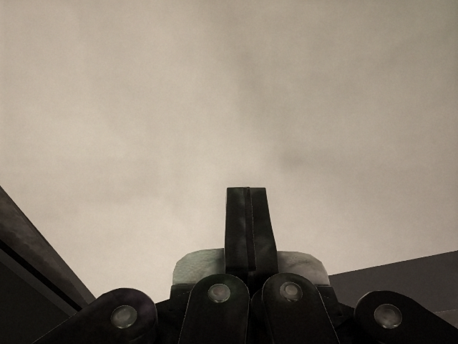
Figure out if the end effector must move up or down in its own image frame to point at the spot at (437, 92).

up

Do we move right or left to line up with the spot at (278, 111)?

right

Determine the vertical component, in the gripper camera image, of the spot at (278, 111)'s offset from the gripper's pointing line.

up 2.4 cm

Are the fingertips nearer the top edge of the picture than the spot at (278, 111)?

no

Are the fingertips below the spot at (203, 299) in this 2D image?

no

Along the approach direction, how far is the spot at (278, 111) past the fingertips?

approximately 2.7 cm

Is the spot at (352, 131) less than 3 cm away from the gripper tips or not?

no

